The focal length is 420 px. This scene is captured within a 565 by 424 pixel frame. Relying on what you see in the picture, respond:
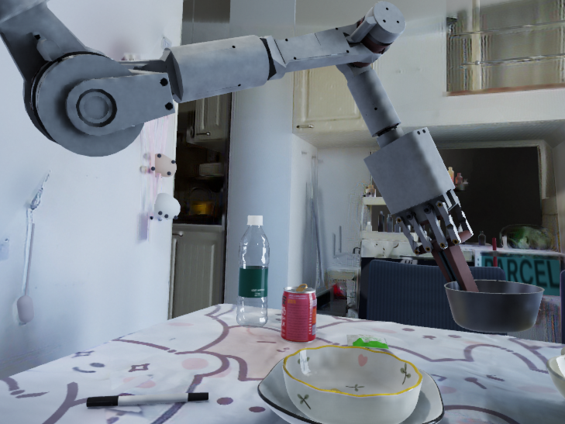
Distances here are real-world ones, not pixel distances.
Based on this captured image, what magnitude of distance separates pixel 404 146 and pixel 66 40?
1.205ft

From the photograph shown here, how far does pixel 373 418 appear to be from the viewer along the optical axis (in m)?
0.406

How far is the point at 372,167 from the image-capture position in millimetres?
543

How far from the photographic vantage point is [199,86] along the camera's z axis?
0.389 metres

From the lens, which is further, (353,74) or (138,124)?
(353,74)

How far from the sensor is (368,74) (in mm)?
521

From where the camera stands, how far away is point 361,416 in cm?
40.5

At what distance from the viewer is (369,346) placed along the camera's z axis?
744 mm

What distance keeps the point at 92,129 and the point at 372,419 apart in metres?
0.351

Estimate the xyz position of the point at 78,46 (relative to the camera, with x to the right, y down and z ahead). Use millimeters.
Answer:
(-148, -121, 293)

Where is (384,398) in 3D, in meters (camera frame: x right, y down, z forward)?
(0.095, 0.171, 0.404)

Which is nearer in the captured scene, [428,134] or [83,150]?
[83,150]

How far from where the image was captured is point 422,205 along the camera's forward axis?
514 mm

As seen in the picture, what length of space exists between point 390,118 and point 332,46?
0.116 m

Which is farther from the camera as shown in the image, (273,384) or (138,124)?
(273,384)

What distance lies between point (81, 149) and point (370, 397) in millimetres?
328

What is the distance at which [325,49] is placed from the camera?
463 millimetres
